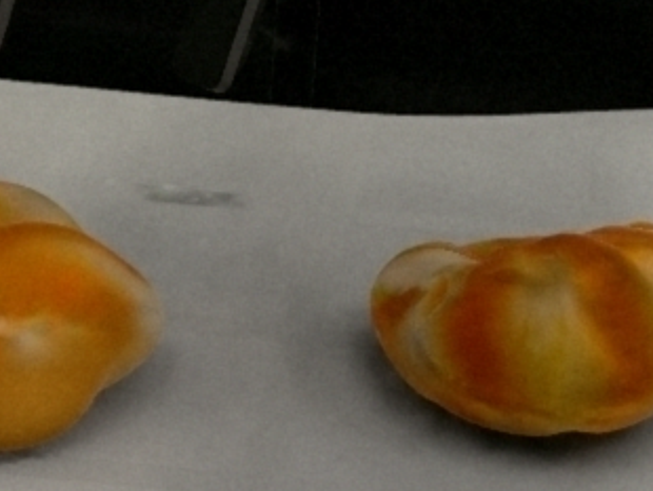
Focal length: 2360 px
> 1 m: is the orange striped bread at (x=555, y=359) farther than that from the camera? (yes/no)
no
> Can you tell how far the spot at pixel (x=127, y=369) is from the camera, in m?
0.711 m
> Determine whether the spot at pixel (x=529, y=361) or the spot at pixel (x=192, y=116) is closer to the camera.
the spot at pixel (x=529, y=361)
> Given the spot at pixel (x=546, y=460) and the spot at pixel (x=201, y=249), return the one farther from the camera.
the spot at pixel (x=201, y=249)
